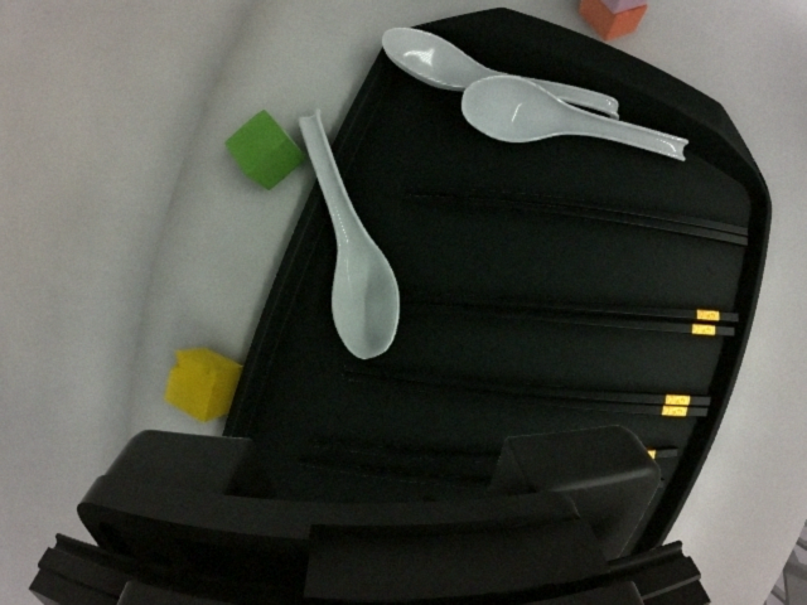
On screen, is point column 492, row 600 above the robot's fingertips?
No.
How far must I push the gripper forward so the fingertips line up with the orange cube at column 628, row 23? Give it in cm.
The orange cube at column 628, row 23 is 16.2cm ahead.
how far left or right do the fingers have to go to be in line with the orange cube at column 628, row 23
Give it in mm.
For the orange cube at column 628, row 23: 177mm to the right.
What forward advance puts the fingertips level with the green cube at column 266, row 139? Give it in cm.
13.7cm more.
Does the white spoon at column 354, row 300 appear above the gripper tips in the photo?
Yes.
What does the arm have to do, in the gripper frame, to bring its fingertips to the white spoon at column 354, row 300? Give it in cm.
In the end effector's own frame, reaching the white spoon at column 354, row 300 takes a move of 1.9cm to the left, 4.5cm up and 11.1cm forward.
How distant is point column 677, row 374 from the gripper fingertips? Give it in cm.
19.5cm, roughly.
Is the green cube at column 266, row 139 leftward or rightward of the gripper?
Left!
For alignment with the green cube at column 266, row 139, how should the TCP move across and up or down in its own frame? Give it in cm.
To line the gripper up with the green cube at column 266, row 139 in its own frame, it should move 7.2cm to the left and 14.0cm up.
